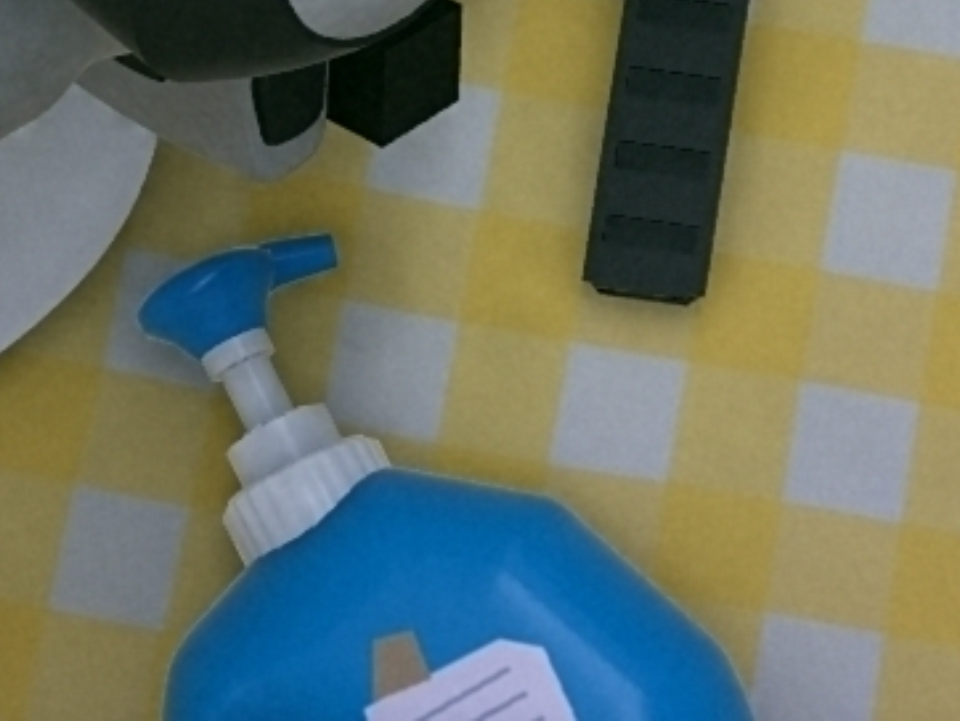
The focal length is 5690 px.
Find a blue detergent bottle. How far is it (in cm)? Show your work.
Location: (197, 308)
Endpoints: (221, 251), (334, 506)
Apparent size = √((334 - 221)² + (506 - 251)²) = 279 px
Real size ≈ 6.4 cm
Distance = focal length · real size / apparent size = 5690 · 6.4 / 279 = 130.5 cm
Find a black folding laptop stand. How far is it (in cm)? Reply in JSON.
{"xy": [640, 253], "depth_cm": 132.1}
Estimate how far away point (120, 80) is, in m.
1.23
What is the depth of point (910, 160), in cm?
132.9
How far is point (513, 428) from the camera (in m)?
1.32
